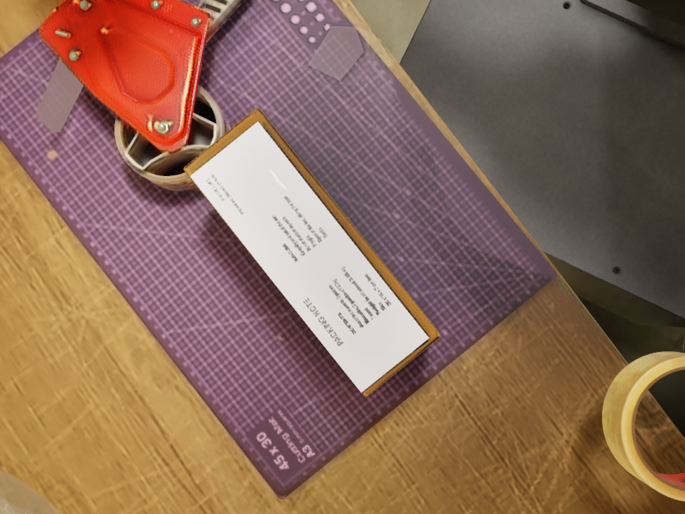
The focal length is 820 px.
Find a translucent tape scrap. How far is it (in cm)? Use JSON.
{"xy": [334, 63], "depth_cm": 70.5}
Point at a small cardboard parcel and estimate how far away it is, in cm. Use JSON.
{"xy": [297, 205], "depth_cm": 56.3}
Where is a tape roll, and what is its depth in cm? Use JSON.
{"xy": [627, 455], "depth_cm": 52.6}
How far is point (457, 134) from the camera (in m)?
1.142
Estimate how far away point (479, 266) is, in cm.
69.1
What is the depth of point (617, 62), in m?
1.142
